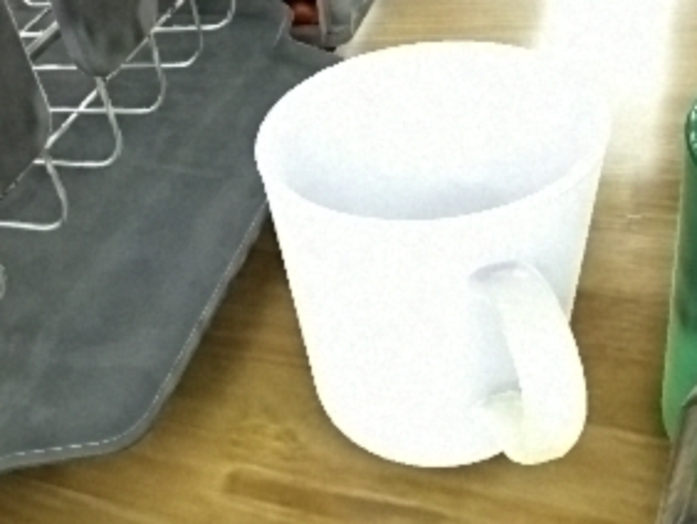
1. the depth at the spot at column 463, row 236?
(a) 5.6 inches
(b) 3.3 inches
a
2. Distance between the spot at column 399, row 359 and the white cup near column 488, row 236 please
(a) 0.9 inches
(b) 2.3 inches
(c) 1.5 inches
c
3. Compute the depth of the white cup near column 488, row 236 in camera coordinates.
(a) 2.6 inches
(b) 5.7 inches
b
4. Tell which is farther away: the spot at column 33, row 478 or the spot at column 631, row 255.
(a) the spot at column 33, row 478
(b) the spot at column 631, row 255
b
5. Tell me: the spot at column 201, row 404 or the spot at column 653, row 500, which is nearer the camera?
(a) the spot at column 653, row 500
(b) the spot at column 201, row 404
a
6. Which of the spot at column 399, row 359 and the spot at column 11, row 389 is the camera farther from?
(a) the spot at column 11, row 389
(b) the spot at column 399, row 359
a
